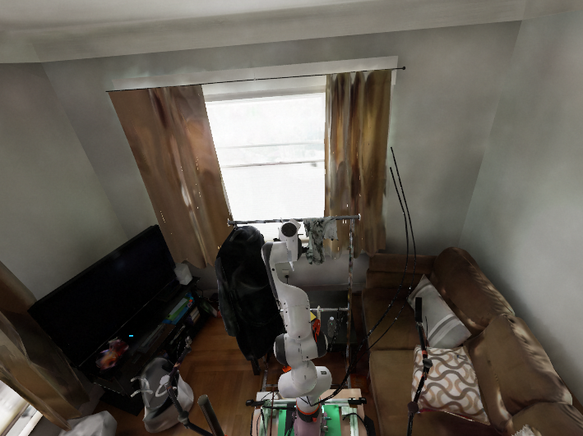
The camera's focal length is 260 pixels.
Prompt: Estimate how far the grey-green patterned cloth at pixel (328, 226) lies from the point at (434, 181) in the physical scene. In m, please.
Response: About 1.40 m

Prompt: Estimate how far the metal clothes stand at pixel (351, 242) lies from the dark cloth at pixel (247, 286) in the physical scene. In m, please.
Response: About 0.68 m

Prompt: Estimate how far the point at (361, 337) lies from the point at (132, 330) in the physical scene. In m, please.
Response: About 2.07 m

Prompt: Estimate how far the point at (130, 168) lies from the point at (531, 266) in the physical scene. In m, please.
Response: About 3.28 m

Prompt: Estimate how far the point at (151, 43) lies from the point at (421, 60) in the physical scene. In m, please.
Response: About 1.95 m

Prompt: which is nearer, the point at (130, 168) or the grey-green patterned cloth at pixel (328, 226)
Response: The grey-green patterned cloth at pixel (328, 226)

